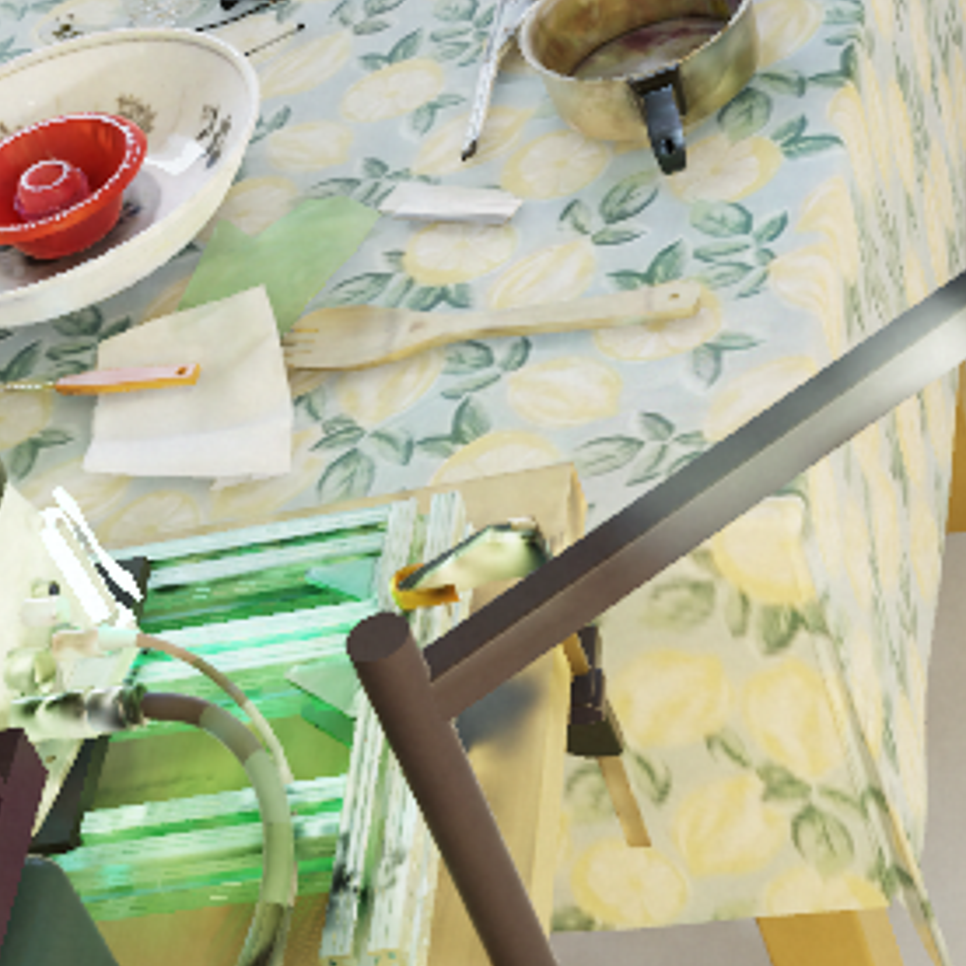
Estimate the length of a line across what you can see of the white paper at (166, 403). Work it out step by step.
True size ≈ 13.2 cm
Endpoints: (94, 419), (286, 377)
Size in pixels = √((286 − 94)² + (419 − 377)²) = 197 px
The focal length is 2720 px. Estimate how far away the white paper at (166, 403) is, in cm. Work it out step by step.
Distance from the camera = focal length × true size / size in pixels = 2720 × 13.2 / 197 = 182.3 cm
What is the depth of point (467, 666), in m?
1.110
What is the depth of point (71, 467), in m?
1.745
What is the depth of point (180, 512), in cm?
166.9
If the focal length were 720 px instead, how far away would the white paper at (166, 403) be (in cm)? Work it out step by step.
Distance from the camera = focal length × true size / size in pixels = 720 × 13.2 / 197 = 48.2 cm
